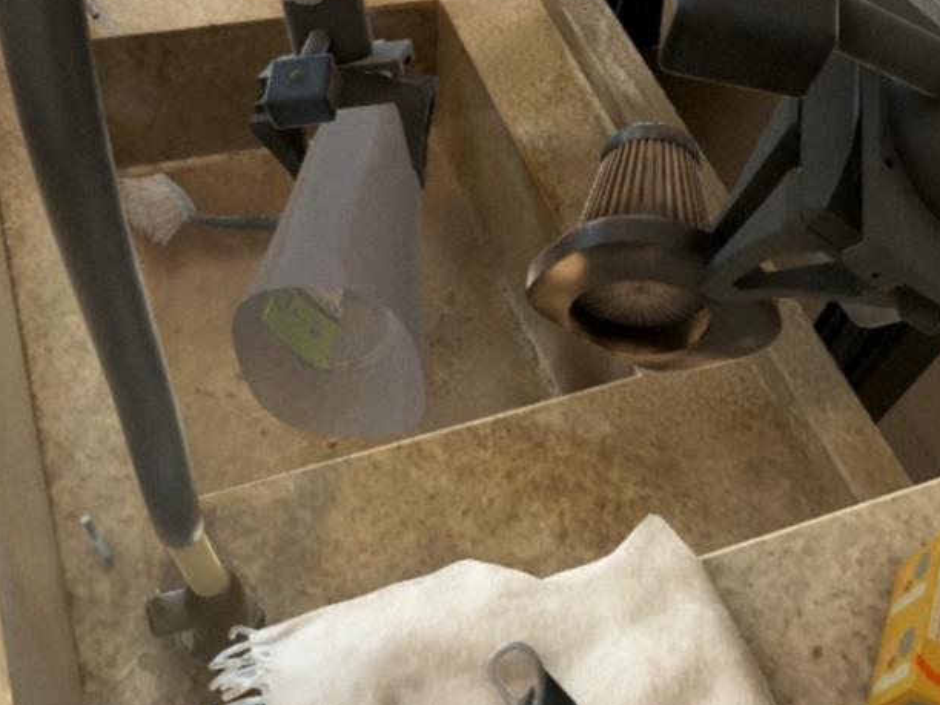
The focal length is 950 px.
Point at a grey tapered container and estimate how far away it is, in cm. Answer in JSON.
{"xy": [340, 243], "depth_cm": 59.8}
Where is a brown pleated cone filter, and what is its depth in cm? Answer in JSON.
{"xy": [630, 269], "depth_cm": 36.4}
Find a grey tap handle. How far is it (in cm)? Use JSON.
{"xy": [165, 624], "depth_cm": 48.9}
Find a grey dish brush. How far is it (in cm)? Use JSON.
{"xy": [168, 206], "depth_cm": 82.7}
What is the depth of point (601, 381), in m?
0.735
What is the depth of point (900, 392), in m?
1.156
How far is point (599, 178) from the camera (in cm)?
41.8
